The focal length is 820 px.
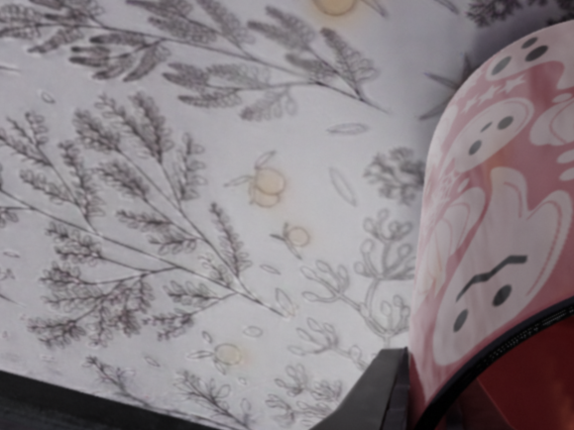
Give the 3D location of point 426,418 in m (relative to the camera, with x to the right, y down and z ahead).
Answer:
(0.018, 0.027, 0.108)

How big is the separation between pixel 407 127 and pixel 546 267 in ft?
0.432

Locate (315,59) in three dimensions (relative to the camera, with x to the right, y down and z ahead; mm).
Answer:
(8, -43, 227)

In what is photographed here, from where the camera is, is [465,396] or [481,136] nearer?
[465,396]

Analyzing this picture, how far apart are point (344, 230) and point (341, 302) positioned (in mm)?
27

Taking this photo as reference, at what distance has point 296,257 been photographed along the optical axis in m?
0.261

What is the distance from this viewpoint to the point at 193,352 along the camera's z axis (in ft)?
0.947

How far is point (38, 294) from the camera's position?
0.944 ft

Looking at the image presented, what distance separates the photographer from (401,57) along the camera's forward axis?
222 mm

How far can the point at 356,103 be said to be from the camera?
0.757ft

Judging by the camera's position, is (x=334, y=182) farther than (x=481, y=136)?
Yes

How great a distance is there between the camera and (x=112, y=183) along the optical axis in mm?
260

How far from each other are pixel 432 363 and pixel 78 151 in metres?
0.170

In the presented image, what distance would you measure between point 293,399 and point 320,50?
0.421 feet

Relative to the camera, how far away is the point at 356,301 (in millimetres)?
265

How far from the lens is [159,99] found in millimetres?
242

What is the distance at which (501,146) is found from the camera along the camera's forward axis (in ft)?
0.477

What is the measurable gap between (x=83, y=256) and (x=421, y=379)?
7.16 inches

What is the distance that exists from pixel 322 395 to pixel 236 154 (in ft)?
0.312

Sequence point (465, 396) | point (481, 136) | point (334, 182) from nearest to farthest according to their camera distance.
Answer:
point (465, 396) < point (481, 136) < point (334, 182)

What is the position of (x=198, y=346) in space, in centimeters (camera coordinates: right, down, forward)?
(-3.0, 4.5, 28.7)

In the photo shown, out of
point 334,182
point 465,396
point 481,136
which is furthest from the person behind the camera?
point 334,182
